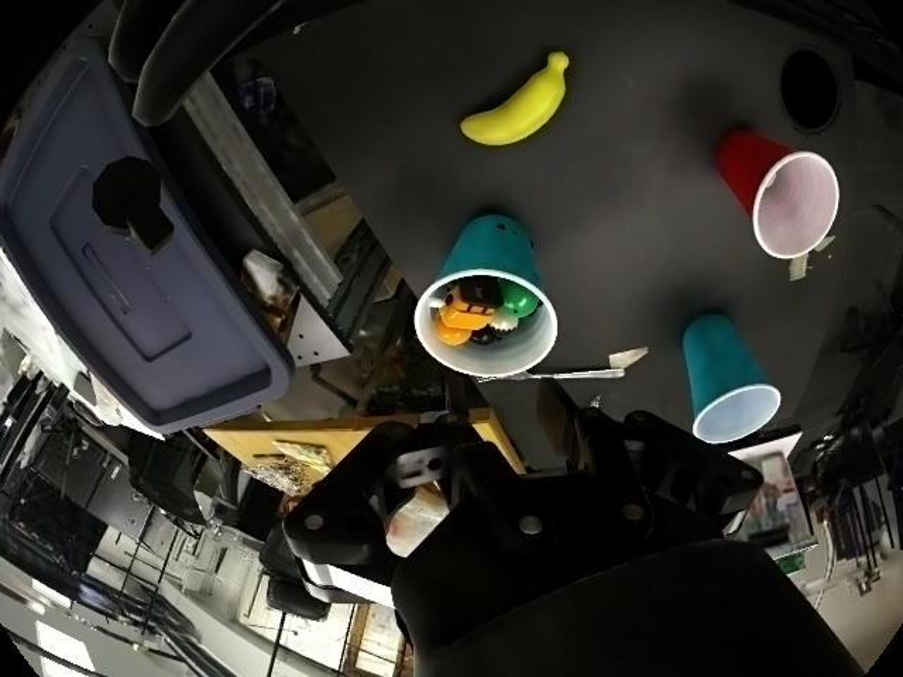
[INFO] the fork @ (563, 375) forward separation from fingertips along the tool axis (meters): 0.23
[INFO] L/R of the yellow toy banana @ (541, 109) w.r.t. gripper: right
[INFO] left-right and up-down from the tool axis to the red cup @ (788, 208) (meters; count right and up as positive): [0.24, 0.12]
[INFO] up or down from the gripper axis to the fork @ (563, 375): down
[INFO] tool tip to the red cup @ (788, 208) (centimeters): 27
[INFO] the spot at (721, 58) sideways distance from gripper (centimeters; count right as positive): 18
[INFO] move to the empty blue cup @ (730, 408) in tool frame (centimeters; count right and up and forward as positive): [29, -9, 11]
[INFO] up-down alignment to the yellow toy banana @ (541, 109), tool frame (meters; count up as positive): 0.16
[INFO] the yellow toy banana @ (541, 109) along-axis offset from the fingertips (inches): 3
